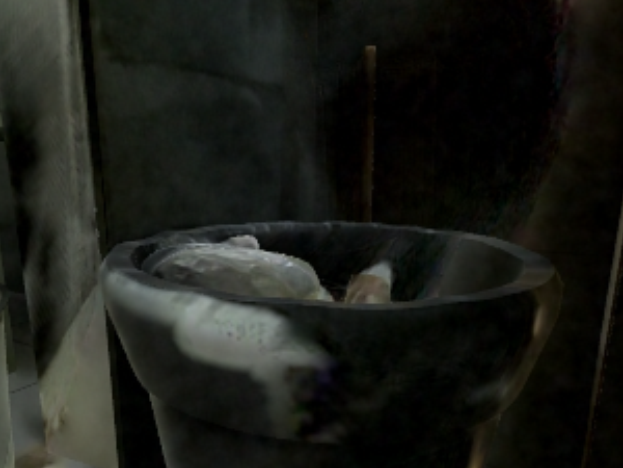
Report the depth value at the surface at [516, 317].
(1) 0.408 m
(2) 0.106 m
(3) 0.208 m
1
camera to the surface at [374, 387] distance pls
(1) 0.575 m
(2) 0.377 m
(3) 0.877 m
2
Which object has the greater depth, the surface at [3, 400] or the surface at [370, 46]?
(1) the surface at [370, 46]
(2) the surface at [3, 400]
1
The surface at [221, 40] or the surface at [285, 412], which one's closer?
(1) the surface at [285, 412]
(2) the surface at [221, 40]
1
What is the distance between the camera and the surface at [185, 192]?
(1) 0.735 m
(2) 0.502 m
1
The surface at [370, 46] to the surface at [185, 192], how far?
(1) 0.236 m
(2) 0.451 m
2
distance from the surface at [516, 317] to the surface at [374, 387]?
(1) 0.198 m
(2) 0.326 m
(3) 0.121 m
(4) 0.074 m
3
